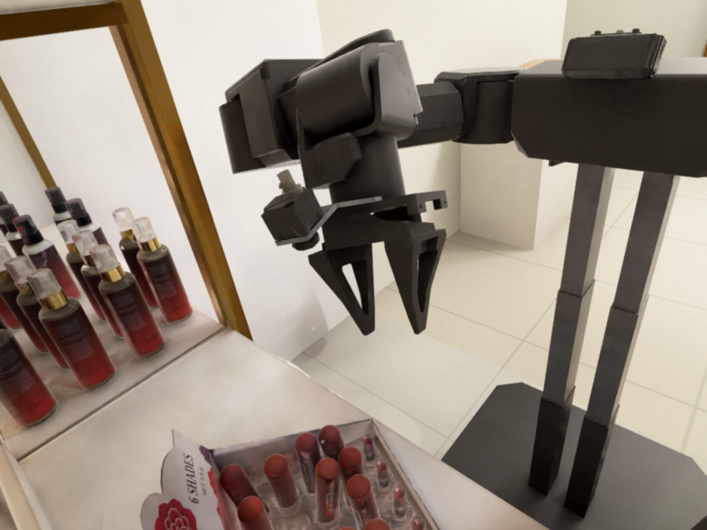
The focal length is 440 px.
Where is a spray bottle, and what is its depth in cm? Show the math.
Location: (119, 288)
Opposite edges: (96, 245), (154, 354)
Span in pixels = sqrt((154 - 96)**2 + (354 - 245)**2) = 123 px
Physical span ~ 18.3 cm
Depth = focal length * physical span / span in pixels = 440 * 18.3 / 123 = 65.5 cm
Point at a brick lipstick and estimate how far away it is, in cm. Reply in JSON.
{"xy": [327, 484], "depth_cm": 37.7}
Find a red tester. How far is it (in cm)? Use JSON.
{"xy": [400, 498], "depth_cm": 38.2}
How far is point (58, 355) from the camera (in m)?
0.645
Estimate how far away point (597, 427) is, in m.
0.944
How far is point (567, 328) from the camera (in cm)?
88.3
